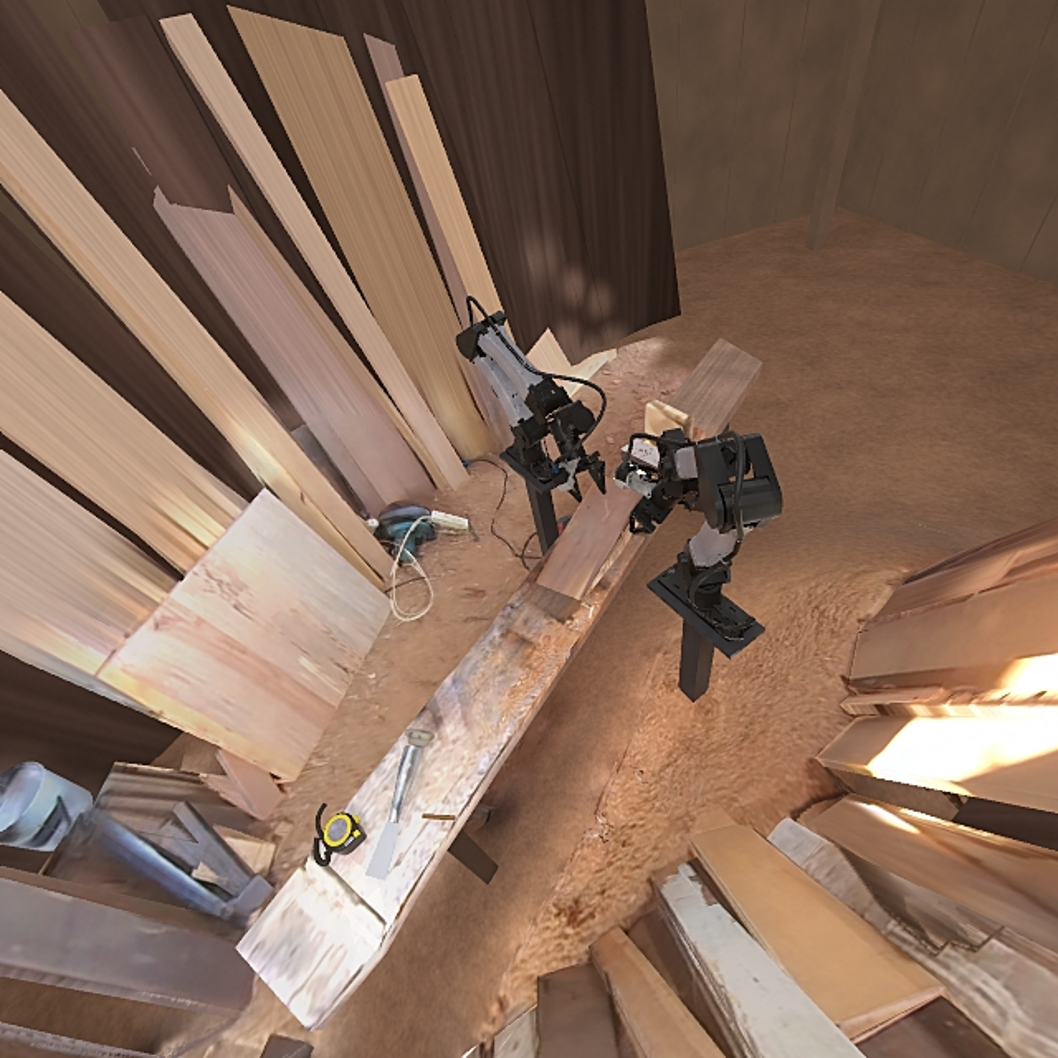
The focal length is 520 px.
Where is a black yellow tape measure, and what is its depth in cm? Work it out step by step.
Location: (338, 830)
Opposite edges: (317, 834), (366, 839)
Size in the image = √((366 − 317)² + (839 − 834)²) = 49 px
Real size ≈ 8.0 cm
Depth = focal length × real size / size in the image = 520 × 8.0 / 49 = 84.9 cm
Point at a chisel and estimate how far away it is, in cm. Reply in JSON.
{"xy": [389, 832], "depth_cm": 85.6}
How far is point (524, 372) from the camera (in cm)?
118.8
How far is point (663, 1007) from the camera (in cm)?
64.5
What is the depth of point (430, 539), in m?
2.156
